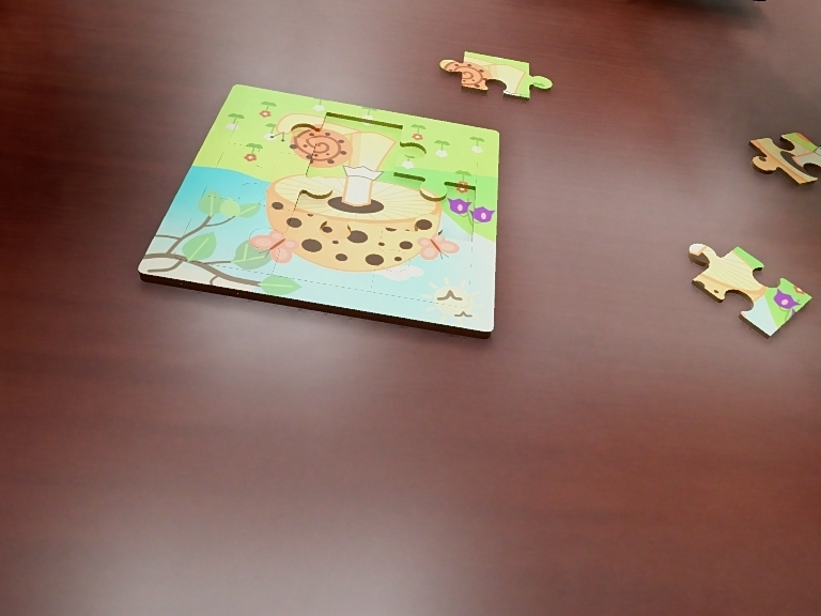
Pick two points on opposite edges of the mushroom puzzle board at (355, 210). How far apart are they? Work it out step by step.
Physical size ≈ 14.4 cm
Endpoints: (183, 181), (495, 234)
Size in pixels = √((495 − 183)² + (234 − 181)²) = 316 px
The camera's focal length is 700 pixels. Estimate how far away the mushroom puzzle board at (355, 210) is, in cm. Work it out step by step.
Distance = focal length × physical size ÷ size in pixels = 700 × 14.4 ÷ 316 = 31.9 cm
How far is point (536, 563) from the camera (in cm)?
22.6
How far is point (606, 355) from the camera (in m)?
0.290
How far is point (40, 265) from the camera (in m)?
0.280
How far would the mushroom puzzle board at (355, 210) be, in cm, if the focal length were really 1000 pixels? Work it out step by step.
Distance = focal length × physical size ÷ size in pixels = 1000 × 14.4 ÷ 316 = 45.6 cm
